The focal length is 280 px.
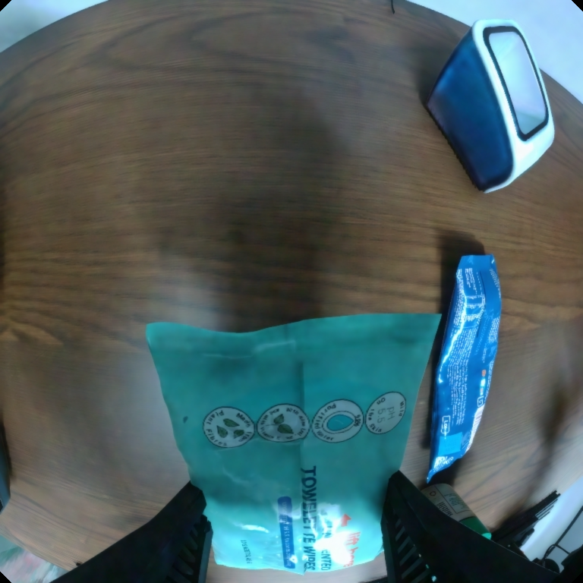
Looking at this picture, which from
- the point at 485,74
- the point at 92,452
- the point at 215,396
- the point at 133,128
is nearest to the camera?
the point at 215,396

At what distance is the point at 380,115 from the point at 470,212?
0.105 m

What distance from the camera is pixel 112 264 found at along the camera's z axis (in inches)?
6.48

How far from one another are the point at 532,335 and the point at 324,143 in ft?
0.902

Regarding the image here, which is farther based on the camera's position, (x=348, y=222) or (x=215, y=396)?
(x=348, y=222)

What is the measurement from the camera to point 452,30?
6.64 inches

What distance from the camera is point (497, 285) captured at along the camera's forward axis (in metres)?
0.173

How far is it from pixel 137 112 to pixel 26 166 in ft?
0.386

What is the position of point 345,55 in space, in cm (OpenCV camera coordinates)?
(4.4, -18.9, 16.5)

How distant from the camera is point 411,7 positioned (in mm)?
162

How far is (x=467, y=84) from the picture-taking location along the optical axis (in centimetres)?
12.0

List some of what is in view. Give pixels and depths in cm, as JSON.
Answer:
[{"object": "blue packet", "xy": [483, 307], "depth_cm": 16.5}]

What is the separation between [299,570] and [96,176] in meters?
0.258

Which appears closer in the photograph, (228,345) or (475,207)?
(228,345)

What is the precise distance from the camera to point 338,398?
0.238 ft

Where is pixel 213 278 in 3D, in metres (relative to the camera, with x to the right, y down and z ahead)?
(-0.050, -0.008, 0.174)

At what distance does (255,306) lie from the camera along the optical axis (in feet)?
0.585

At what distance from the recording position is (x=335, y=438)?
2.83 inches
